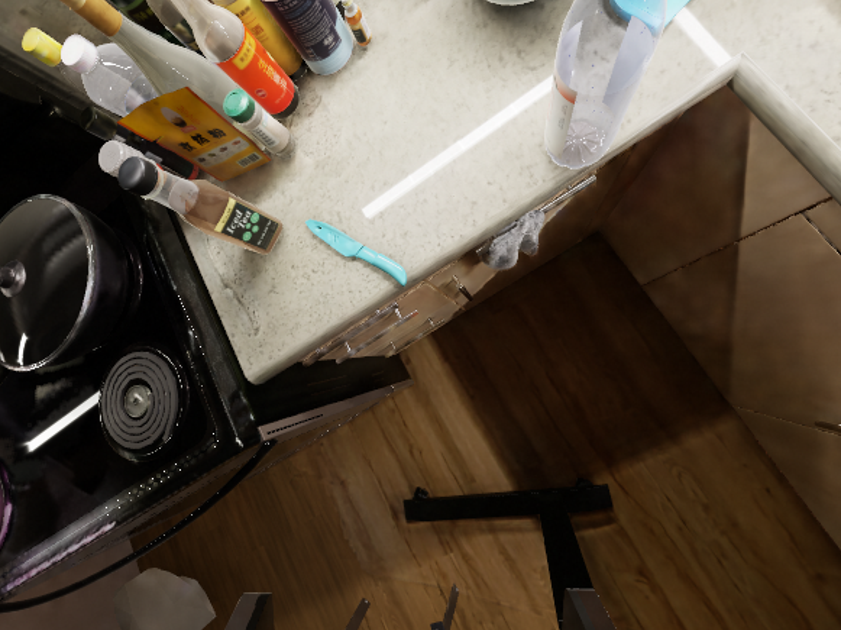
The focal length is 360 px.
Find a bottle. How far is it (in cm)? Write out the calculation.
Position in the image: (235, 63)
Edge pixels: (208, 59), (242, 24)
Size in the image = √((242 − 208)² + (59 − 24)²) = 49 px
Actual size ≈ 6.4 cm
Distance = focal length × actual size ÷ size in the image = 360 × 6.4 ÷ 49 = 47.0 cm
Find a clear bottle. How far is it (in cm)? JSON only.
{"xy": [607, 35], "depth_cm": 27.2}
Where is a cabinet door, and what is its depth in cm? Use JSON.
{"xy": [809, 345], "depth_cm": 61.5}
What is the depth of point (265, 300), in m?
0.578
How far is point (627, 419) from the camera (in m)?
1.159
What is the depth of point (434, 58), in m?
0.537
